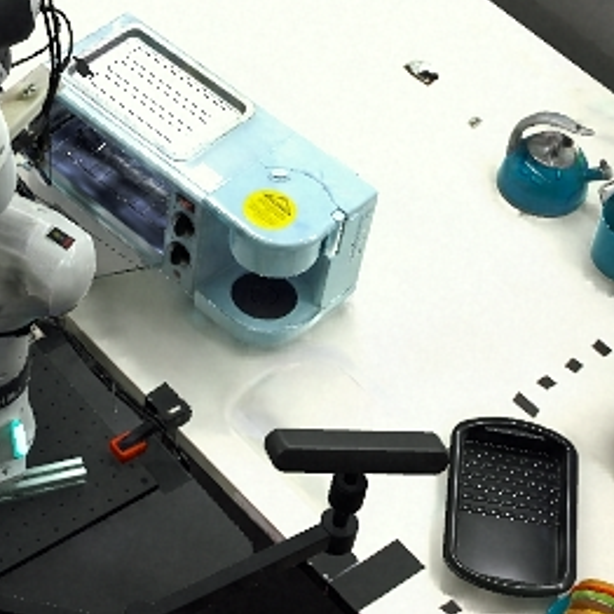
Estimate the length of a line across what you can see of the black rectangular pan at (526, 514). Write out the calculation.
Actual size: about 15.5 cm
Edges: (445, 505), (576, 509)
Size in pixels = sqrt((576 - 445)^2 + (509 - 505)^2) = 131 px
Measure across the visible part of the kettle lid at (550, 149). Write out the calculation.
Actual size: about 7.0 cm
Edges: (527, 149), (578, 149)
Size in pixels = 578 - 527 = 51 px
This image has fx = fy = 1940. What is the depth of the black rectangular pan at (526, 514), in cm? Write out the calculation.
Distance = focal length * actual size / size in pixels = 1940 * 15.5 / 131 = 229.5 cm
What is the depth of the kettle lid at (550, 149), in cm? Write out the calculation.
Distance = focal length * actual size / size in pixels = 1940 * 7.0 / 51 = 266.3 cm
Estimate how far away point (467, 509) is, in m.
2.327
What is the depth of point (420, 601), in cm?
224.3
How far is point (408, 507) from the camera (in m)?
2.329
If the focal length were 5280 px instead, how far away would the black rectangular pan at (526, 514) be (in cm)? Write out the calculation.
Distance = focal length * actual size / size in pixels = 5280 * 15.5 / 131 = 624.7 cm
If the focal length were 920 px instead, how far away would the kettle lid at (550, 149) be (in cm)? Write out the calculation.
Distance = focal length * actual size / size in pixels = 920 * 7.0 / 51 = 126.3 cm
